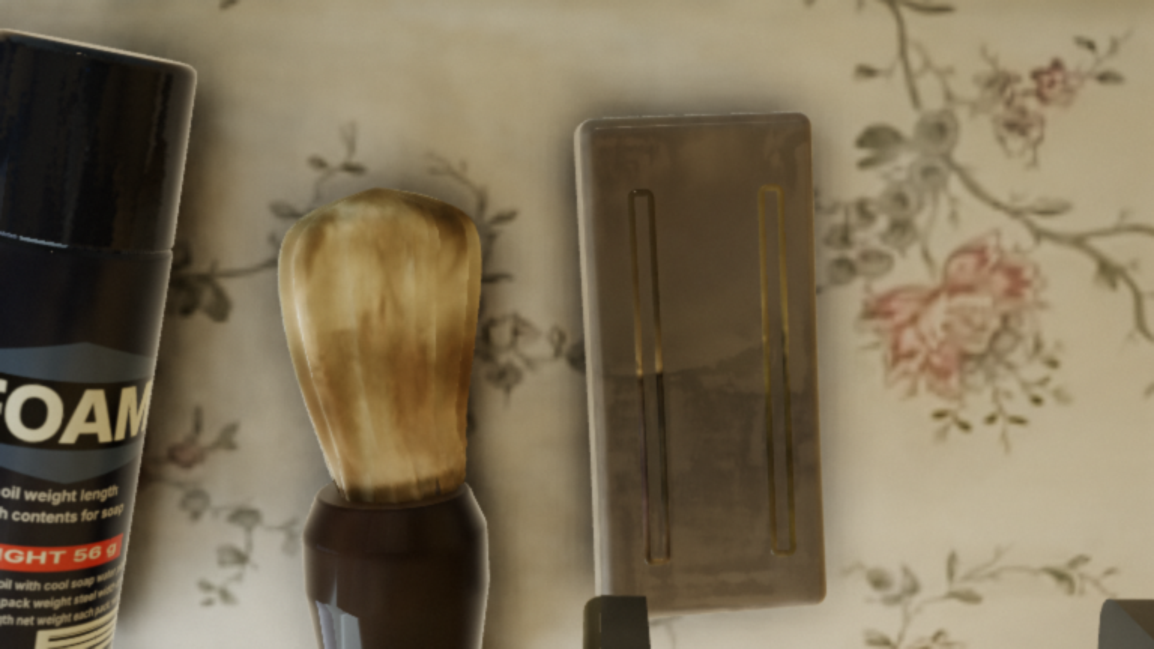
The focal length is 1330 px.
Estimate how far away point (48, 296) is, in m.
0.221
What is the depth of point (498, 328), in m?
0.261
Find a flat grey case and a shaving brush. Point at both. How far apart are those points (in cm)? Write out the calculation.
Flat grey case: at (675, 431), depth ≈ 25.0 cm
Shaving brush: at (400, 482), depth ≈ 24.2 cm
Gap in the image plane ≈ 5.1 cm
Depth gap = 25.0 − 24.2 = 0.8 cm
Straight-line distance = √(gap in the image plane² + depth gap²) = √(5.1² + 0.8²) = 5.2 cm
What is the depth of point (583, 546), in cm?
26.8
